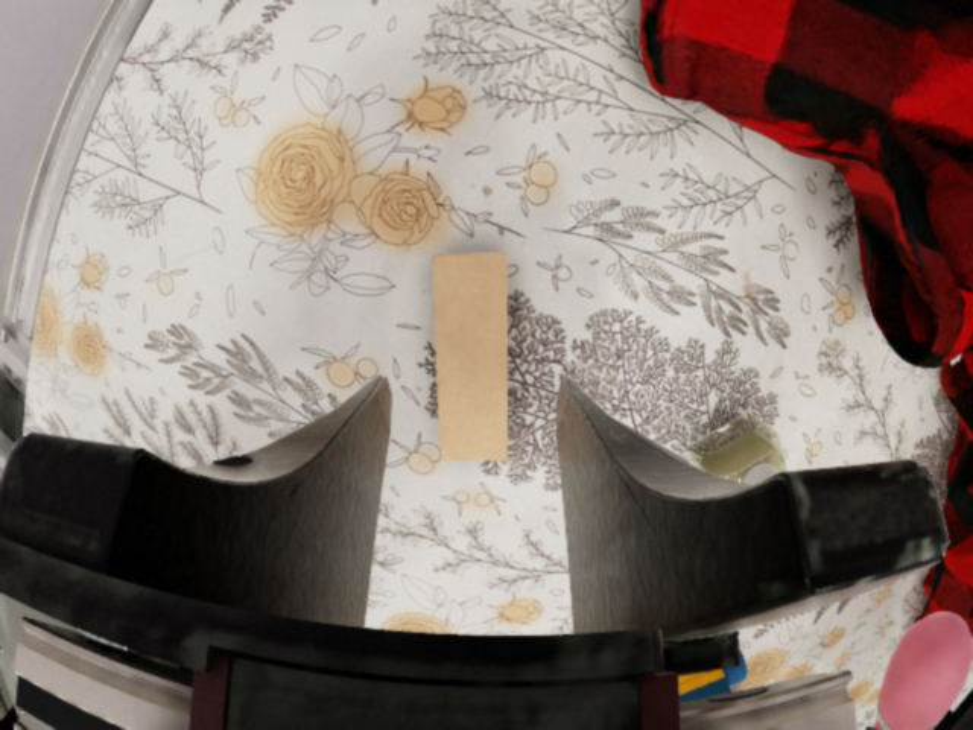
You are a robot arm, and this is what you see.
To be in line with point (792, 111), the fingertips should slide ten centimetres right.
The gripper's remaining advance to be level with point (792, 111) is five centimetres.
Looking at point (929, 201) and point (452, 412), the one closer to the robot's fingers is point (452, 412).
